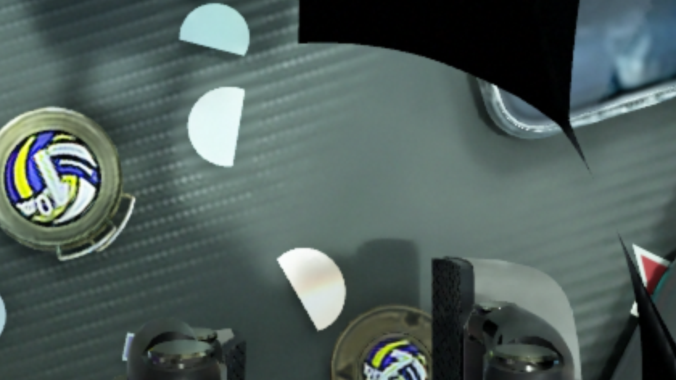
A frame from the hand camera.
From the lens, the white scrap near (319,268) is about 18.8 cm away.
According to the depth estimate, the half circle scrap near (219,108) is 18.6 cm from the camera.
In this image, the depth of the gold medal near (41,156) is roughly 18.2 cm.
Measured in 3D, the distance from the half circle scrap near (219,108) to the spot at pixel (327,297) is 6.2 cm.
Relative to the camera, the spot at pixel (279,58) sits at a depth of 18.8 cm.
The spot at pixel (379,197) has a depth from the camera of 19.0 cm.
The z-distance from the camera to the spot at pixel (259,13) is 18.8 cm.
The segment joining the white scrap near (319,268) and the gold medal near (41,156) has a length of 8.5 cm.
